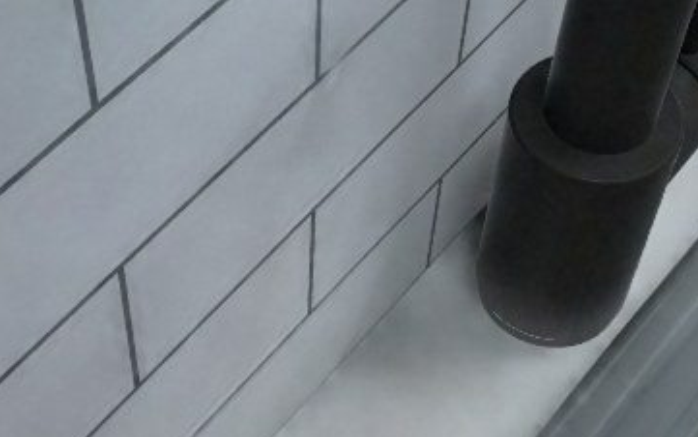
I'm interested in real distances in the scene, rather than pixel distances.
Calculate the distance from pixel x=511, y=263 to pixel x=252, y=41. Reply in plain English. Somewhere around 125 millimeters.
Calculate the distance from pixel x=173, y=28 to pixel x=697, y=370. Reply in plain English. Somewhere around 230 millimeters.
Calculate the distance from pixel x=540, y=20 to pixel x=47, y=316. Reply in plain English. Somewhere around 159 millimeters.
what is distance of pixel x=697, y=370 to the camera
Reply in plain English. 385 millimeters, roughly.
